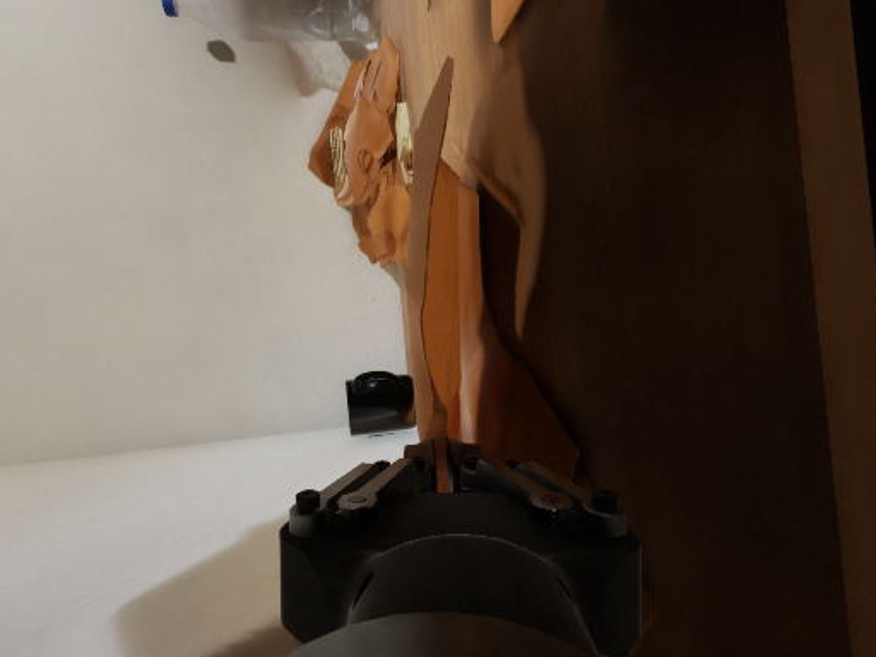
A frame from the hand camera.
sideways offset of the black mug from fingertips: left 6.7 cm
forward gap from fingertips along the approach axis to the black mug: 41.5 cm
